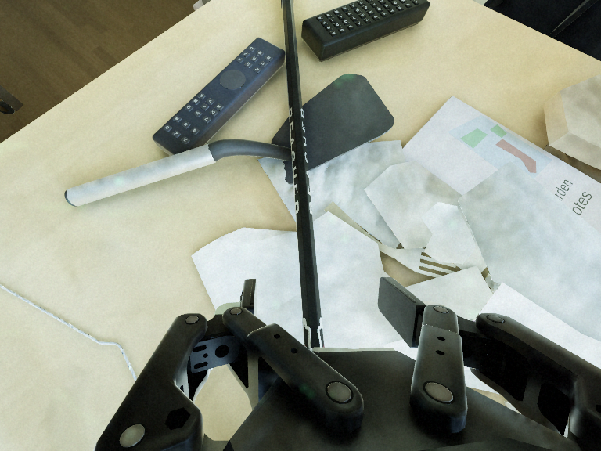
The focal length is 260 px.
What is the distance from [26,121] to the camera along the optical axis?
1071 mm

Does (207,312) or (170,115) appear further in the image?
(170,115)

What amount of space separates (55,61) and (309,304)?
1.93 m

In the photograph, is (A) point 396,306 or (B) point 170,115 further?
(B) point 170,115

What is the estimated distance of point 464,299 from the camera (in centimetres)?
24.6

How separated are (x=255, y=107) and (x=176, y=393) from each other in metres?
0.32

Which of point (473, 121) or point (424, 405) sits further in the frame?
point (473, 121)

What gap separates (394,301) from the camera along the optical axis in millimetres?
149

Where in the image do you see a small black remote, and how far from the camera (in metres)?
(352, 19), 0.342 metres

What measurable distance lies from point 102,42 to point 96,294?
1770 millimetres

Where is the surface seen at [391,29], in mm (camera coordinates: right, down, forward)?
(115, -261, 366)

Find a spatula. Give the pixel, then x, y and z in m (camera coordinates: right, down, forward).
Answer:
(343,104), at (0.042, -0.131, 0.289)

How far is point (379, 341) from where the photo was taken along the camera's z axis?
9.56 inches

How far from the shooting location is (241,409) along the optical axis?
0.695ft

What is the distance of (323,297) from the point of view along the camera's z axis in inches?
9.79

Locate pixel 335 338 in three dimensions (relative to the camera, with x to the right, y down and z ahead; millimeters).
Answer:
(27, 101, 239)

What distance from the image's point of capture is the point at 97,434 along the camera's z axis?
0.623 ft

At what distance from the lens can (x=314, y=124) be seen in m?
0.29

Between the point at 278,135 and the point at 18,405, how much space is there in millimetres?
356
